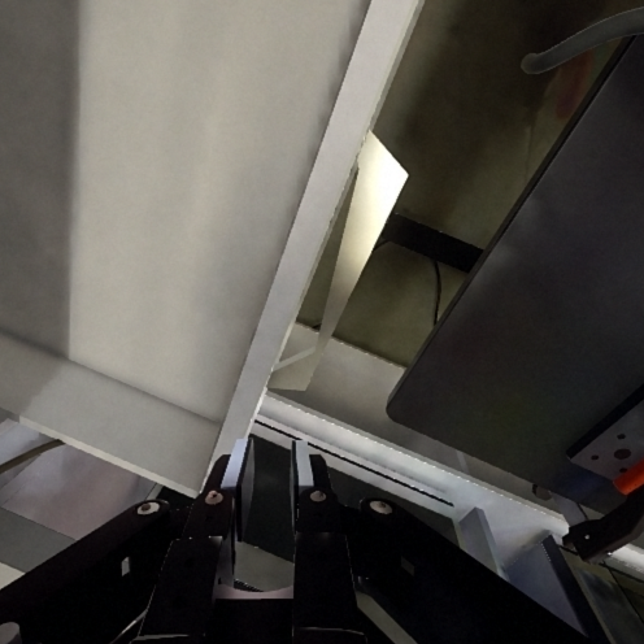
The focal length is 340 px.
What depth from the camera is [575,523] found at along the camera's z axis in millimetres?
318

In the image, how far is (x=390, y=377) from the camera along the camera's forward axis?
1.04 metres

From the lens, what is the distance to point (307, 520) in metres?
0.09

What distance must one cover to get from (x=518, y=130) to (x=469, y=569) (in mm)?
1042

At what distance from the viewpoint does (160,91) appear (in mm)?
303

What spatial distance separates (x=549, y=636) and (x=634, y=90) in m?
0.27

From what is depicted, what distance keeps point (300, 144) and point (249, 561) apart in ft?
1.57

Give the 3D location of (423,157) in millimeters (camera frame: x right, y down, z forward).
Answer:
(244, -406, 925)

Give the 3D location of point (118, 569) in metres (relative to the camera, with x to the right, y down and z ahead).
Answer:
(-0.052, 0.063, 0.076)

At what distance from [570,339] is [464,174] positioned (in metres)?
0.78

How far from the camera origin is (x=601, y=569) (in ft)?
2.16

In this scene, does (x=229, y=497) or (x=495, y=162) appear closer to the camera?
(x=229, y=497)

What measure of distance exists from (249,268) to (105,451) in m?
0.25

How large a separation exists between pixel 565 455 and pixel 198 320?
377mm

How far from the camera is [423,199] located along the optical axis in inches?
37.75

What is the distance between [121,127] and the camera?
31.5 centimetres

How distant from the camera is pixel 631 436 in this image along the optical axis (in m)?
0.28

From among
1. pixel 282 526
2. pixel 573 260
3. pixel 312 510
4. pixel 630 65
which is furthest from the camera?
pixel 282 526

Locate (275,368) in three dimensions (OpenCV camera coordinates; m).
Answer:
(-0.036, 0.035, 0.244)

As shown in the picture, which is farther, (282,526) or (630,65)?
(282,526)

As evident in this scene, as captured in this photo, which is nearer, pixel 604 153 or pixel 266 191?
pixel 604 153

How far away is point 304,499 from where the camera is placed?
0.10 m

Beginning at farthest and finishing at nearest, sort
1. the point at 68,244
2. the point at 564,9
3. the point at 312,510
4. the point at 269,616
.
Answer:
1. the point at 564,9
2. the point at 68,244
3. the point at 312,510
4. the point at 269,616
